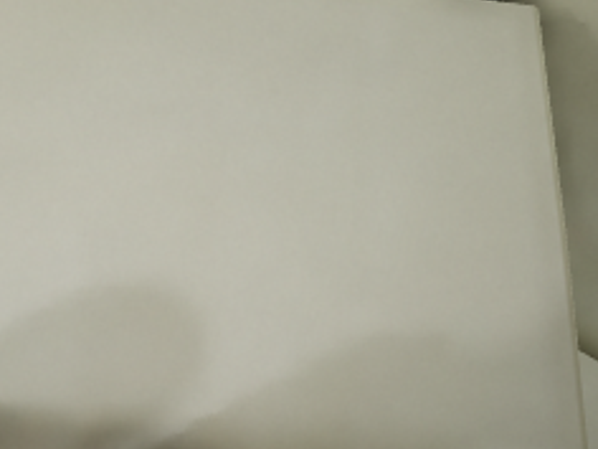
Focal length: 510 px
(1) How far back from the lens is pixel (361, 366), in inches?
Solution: 9.8 inches.
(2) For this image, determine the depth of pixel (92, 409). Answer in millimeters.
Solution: 197 millimeters.
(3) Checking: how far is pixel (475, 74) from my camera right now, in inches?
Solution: 13.1 inches.
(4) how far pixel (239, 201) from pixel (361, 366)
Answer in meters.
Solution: 0.096 meters.
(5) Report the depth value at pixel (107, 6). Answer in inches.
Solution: 10.5 inches.
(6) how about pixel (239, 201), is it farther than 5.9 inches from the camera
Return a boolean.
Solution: True
